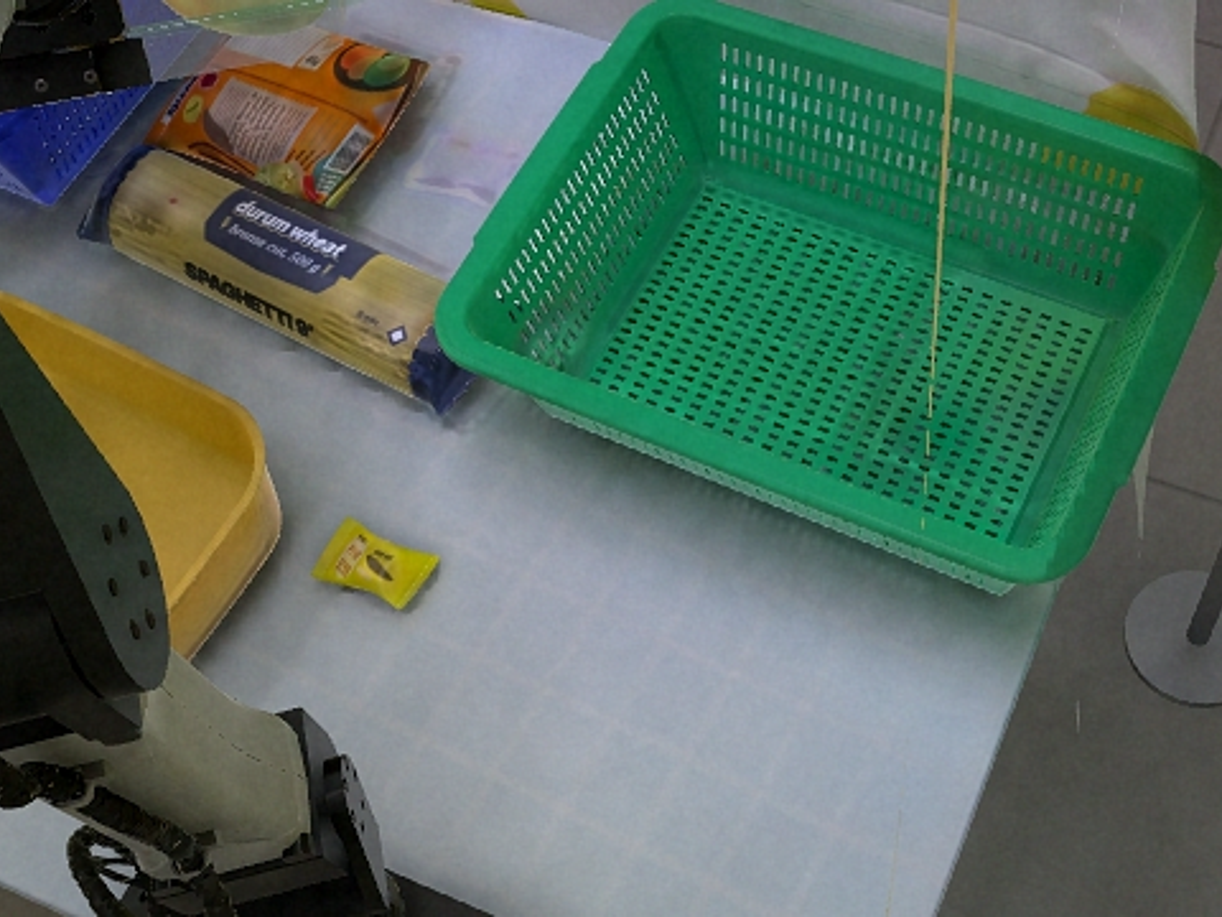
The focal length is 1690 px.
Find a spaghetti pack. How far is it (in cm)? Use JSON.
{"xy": [194, 210], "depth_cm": 97.1}
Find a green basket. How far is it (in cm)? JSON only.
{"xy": [1062, 482], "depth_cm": 85.7}
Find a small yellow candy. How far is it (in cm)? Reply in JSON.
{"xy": [365, 556], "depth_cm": 88.4}
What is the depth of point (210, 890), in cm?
59.4
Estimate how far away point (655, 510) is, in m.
0.908
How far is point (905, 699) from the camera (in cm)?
84.8
